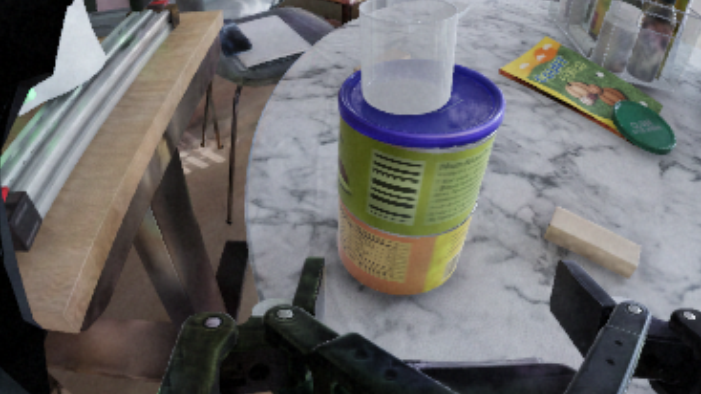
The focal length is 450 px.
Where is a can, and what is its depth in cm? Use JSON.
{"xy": [453, 175], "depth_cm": 21.3}
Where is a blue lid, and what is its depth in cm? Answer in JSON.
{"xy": [470, 98], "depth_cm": 22.4}
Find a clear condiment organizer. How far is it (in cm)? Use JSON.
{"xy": [573, 0], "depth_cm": 59.5}
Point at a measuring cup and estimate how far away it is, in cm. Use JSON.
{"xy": [415, 81], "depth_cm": 19.5}
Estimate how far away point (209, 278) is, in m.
0.807
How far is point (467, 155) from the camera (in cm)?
20.8
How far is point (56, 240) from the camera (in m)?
0.331
